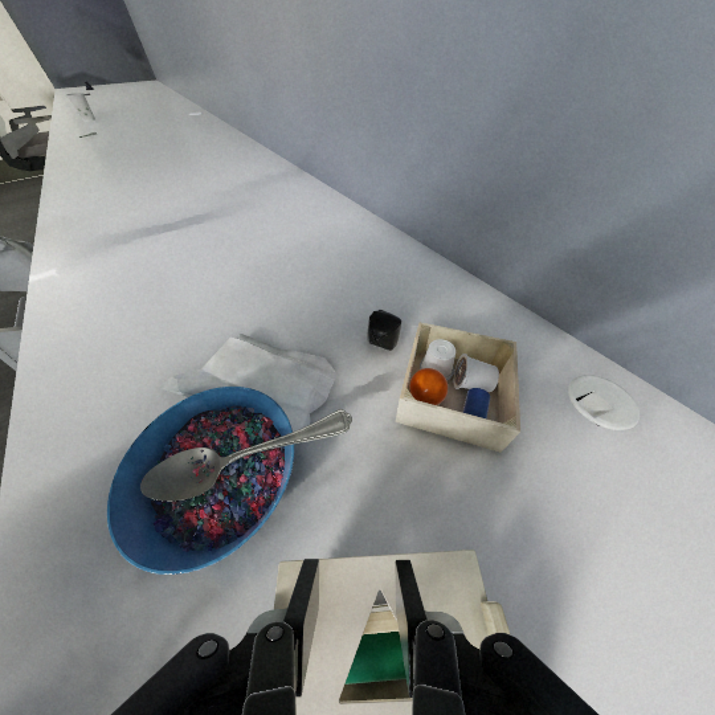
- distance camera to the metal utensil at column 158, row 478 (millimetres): 306
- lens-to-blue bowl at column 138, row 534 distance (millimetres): 282
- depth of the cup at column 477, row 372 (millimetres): 380
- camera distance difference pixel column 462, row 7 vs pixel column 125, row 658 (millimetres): 87
